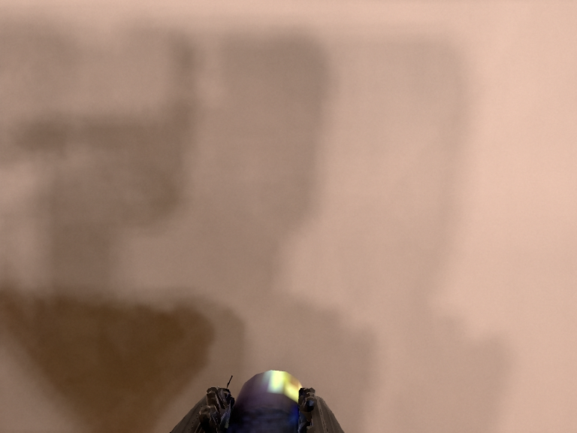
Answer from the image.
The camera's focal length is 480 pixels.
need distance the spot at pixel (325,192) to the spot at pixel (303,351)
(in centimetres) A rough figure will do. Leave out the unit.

5

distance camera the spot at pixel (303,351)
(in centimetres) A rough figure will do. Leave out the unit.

14

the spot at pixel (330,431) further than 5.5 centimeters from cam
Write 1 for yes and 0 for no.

1

